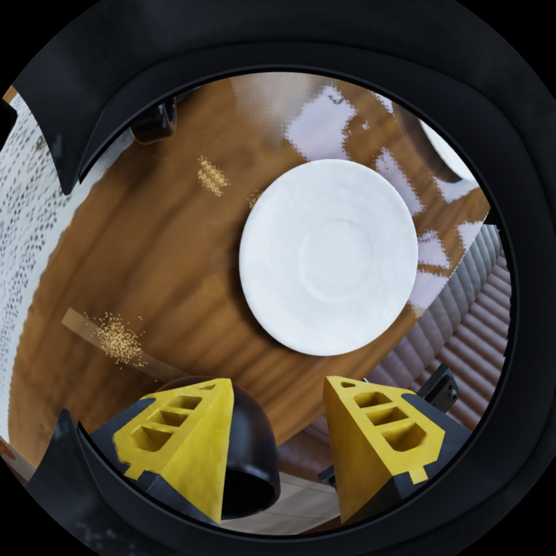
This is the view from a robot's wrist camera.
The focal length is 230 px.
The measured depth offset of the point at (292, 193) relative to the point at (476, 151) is 116 mm.
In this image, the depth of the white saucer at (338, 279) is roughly 149 mm.
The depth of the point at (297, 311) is 143 mm.
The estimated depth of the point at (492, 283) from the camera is 666 mm.
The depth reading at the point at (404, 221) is 142 mm.
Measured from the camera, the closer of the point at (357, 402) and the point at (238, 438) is the point at (357, 402).
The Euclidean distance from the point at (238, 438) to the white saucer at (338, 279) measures 113 mm.
